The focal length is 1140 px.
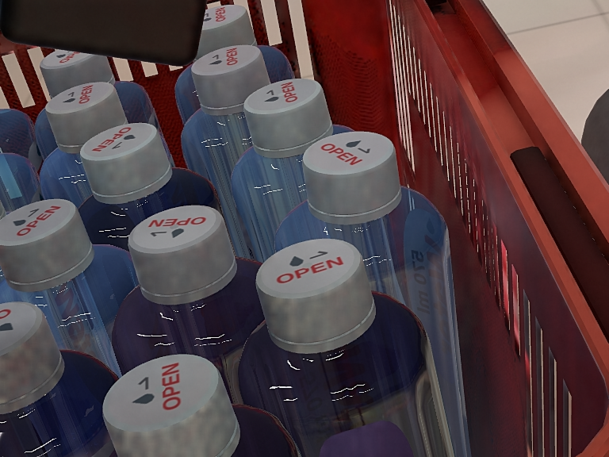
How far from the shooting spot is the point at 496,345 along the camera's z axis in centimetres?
37.4

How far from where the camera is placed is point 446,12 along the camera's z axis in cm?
45.9

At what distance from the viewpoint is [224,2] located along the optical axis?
602 millimetres

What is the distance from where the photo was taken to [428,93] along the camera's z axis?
1.489 ft

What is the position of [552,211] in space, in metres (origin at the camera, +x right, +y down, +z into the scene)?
(0.065, -0.004, 0.298)

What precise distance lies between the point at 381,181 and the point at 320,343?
7.5 centimetres

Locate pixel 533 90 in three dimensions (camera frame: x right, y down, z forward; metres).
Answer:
(0.071, -0.043, 0.355)

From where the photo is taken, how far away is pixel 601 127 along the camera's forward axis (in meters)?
0.524

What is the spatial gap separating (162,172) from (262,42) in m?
0.193

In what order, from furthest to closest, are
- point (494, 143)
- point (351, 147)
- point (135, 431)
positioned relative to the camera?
point (351, 147) → point (494, 143) → point (135, 431)

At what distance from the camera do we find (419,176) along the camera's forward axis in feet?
1.727

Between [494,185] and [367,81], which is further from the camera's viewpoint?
[367,81]

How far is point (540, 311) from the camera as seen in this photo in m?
0.291

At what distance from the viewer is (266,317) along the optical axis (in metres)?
0.327

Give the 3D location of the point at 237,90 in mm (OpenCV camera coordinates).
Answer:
(-28, -58, 479)

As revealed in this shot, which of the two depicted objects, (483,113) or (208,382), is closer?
(208,382)

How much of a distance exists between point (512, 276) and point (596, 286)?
0.068m

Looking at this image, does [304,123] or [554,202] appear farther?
[304,123]

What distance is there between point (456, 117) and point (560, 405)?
0.443 ft

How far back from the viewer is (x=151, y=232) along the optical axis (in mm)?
363

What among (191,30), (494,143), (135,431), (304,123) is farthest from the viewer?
(304,123)

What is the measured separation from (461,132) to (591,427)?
0.503ft
